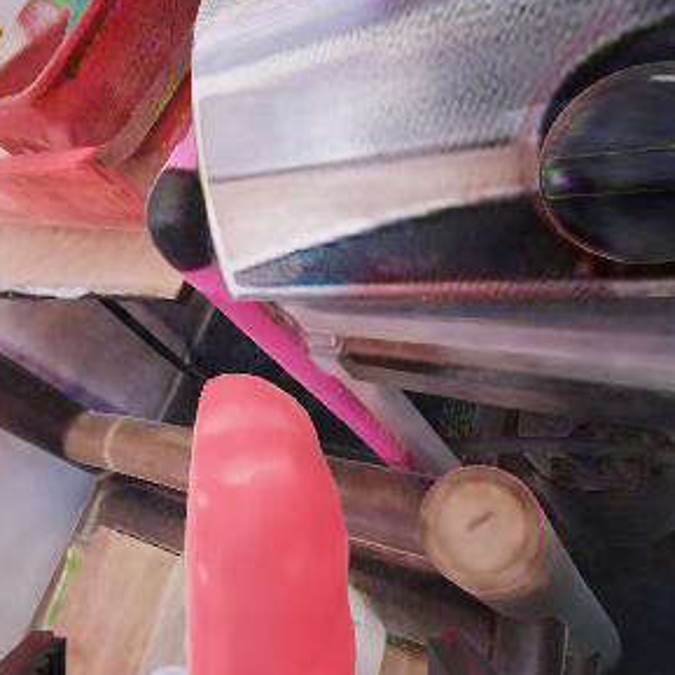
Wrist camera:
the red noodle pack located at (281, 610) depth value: 15 cm.
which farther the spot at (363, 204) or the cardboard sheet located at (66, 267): The cardboard sheet located at (66, 267).
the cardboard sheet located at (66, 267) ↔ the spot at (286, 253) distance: 26 cm.
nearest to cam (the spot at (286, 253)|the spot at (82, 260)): The spot at (286, 253).
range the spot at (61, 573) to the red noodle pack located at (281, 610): 56 cm.
